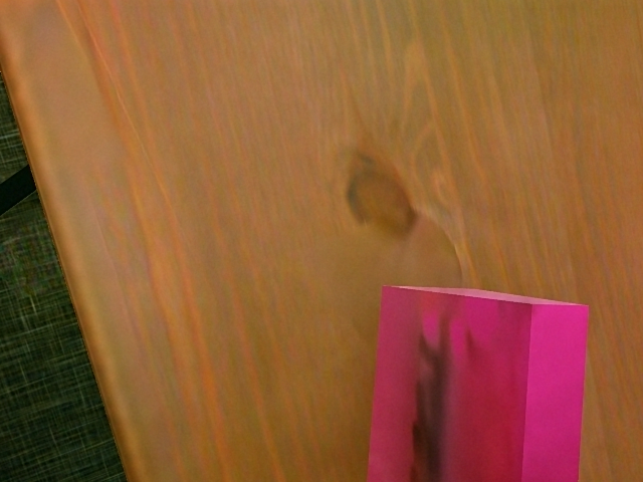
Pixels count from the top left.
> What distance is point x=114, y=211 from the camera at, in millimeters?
204 mm.
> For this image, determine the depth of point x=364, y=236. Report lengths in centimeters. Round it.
23 cm.
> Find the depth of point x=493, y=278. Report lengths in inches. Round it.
10 in.
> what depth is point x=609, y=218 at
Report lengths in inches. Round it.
10 in.
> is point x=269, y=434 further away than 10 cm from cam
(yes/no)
Yes.
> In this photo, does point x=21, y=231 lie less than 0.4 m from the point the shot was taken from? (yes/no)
No.
